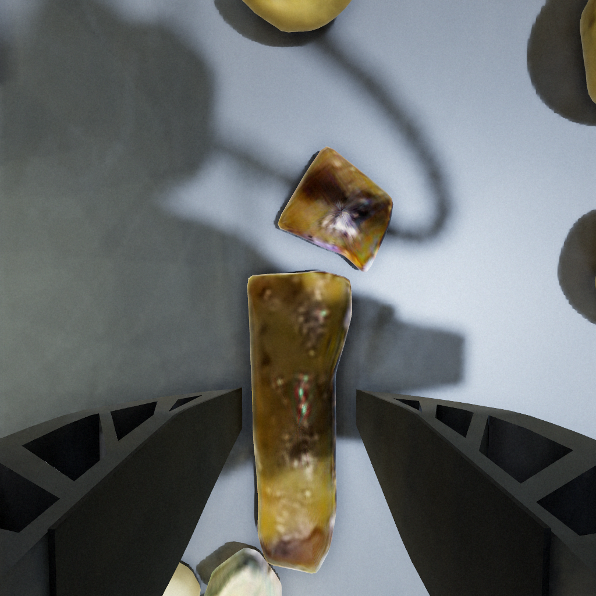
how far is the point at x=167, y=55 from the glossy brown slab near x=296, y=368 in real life Close to 92 mm.
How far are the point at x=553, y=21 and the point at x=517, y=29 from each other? I'd say 10 mm.
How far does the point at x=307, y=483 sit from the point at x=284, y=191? I get 80 mm.
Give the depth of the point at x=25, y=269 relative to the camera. Depth: 104 mm.
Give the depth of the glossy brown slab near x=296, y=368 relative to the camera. Depth: 94 mm.
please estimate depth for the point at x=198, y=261 104 mm.
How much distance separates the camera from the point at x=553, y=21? I'd estimate 98 mm.
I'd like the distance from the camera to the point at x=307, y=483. 97 mm.
